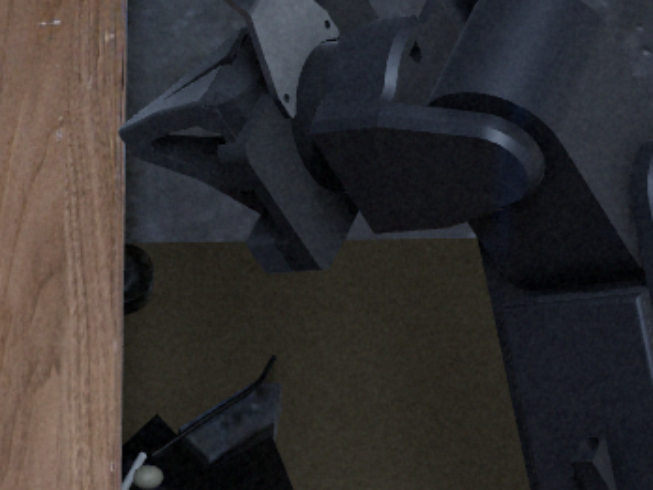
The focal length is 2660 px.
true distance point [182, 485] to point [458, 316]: 0.3 meters
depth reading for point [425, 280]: 2.5 meters
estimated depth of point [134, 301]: 2.5 meters
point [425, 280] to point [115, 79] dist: 1.0 meters
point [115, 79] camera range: 1.5 meters
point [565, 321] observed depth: 1.0 meters
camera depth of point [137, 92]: 2.4 meters
